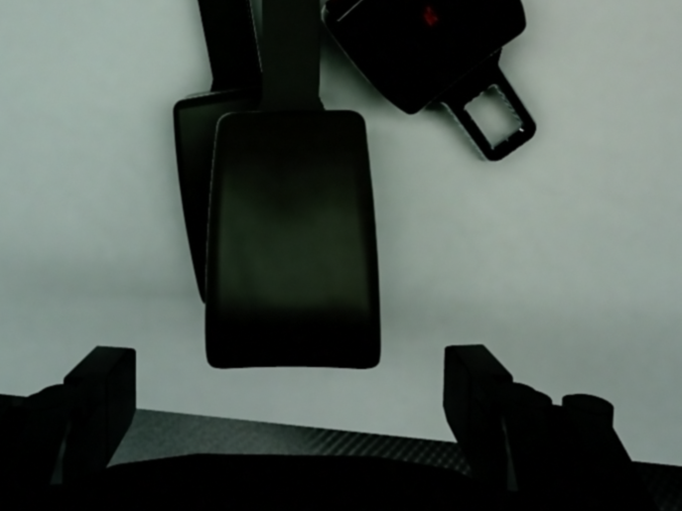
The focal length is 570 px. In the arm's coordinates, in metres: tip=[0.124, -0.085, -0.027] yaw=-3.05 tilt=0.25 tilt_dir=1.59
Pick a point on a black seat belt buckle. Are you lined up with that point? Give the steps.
Black seat belt buckle: at (314, 301)
Spot straight below the gripper: (294, 309)
Gap right in the image ≈ 0.005 m
Gap up in the image ≈ 0.002 m
Image right, in the arm's axes = (cos(yaw), sin(yaw)) = (cos(-3.05), sin(-3.05)) = (-0.996, -0.091)
Image up, in the arm's axes = (-sin(yaw), cos(yaw)) = (0.091, -0.996)
Move = gap right × image right + gap up × image up = 0.005 × (-0.996, -0.091) + 0.002 × (0.091, -0.996) = (-0.005, -0.002) m
New position = tip + move = (0.124, -0.085) + (-0.005, -0.002) = (0.119, -0.087) m
Length of the move = √((-0.005)² + (-0.002)²) = 0.005 m
Lined up (within 0.02 m)? 0.005 < 0.02, so yes
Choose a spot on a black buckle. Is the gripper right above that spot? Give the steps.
Black buckle: at (424, 53)
Spot straight below the gripper: (294, 309)
Gap right in the image ≈ 0.038 m
Gap up in the image ≈ 0.065 m
Image right, in the arm's axes = (cos(yaw), sin(yaw)) = (cos(-3.05), sin(-3.05)) = (-0.996, -0.091)
Image up, in the arm's axes = (-sin(yaw), cos(yaw)) = (0.091, -0.996)
Move = gap right × image right + gap up × image up = 0.038 × (-0.996, -0.091) + 0.065 × (0.091, -0.996) = (-0.032, -0.068) m
New position = tip + move = (0.124, -0.085) + (-0.032, -0.068) = (0.092, -0.153) m
Length of the move = √((-0.032)² + (-0.068)²) = 0.075 m
Lined up (within 0.02 m)? 0.075 ≥ 0.02, so no
